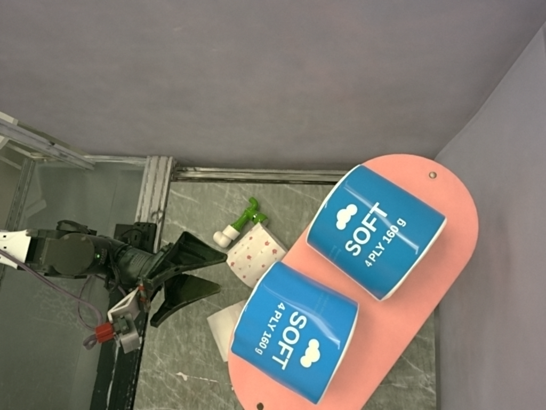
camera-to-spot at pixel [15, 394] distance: 33.9 in
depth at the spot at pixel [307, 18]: 15.4 in
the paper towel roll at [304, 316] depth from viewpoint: 11.6 in
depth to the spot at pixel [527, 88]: 16.0 in
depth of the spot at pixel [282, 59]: 18.5 in
